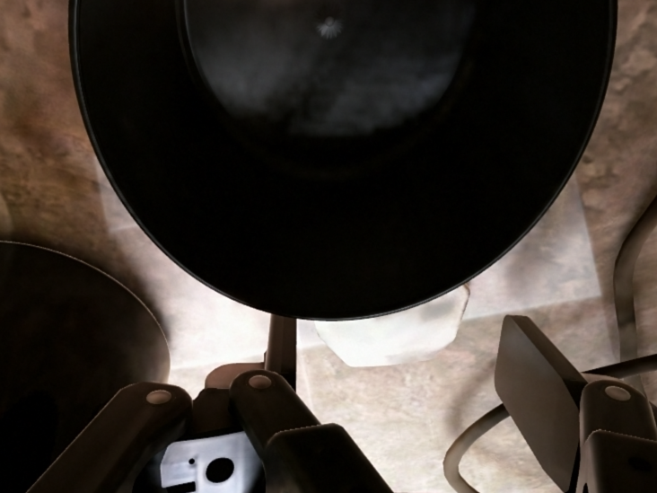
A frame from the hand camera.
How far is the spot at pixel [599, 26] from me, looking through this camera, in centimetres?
9.5 centimetres

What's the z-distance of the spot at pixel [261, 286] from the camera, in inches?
5.0 inches

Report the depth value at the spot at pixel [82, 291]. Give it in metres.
0.157 metres

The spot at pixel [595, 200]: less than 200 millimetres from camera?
Yes

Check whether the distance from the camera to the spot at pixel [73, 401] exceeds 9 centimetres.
Yes

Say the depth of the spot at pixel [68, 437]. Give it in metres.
0.130 metres

